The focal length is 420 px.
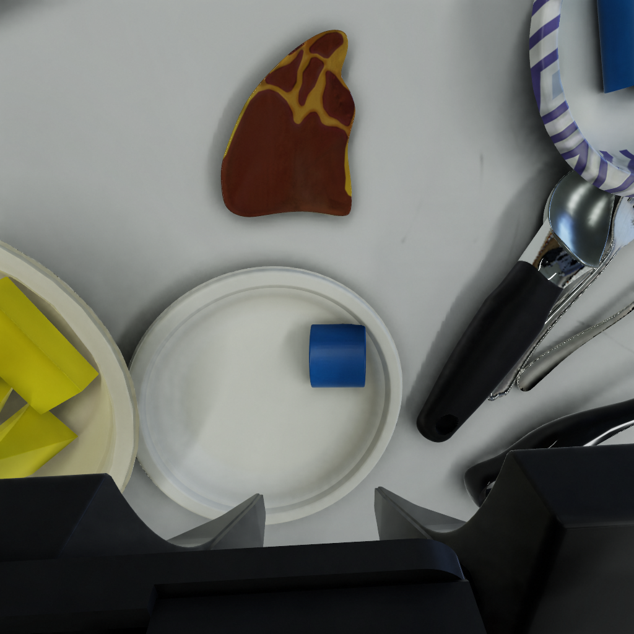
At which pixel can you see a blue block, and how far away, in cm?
(337,347), 21.8 cm

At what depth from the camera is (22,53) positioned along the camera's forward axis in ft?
0.58

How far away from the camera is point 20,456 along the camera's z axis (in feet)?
0.57

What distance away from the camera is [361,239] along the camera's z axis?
22.9 cm

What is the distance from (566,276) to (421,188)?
0.301 feet

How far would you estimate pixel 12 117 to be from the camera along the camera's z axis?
0.601 ft

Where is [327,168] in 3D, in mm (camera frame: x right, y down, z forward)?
(5, -73, 205)

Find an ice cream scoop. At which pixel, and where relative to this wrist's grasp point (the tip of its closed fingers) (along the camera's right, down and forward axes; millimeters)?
(514,305), offset (107, -74, 73)

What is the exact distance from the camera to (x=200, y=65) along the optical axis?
0.19 meters

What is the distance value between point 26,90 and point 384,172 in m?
0.17

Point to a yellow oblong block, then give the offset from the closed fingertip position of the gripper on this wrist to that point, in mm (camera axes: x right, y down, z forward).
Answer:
(43, 366), offset (-124, -45, 33)

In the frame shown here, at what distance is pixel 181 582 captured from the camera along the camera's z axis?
3.8 cm

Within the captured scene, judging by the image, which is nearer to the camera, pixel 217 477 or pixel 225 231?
pixel 225 231

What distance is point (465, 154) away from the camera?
0.750 ft

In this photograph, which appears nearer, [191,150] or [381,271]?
[191,150]

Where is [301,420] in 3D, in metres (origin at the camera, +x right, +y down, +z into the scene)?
(-0.009, 0.060, 0.246)

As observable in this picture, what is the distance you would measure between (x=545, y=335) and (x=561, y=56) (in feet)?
0.51

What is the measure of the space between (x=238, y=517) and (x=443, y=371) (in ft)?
0.55

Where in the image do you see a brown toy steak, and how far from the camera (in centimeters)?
(264,166), 19.9 centimeters

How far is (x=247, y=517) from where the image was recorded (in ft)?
0.40
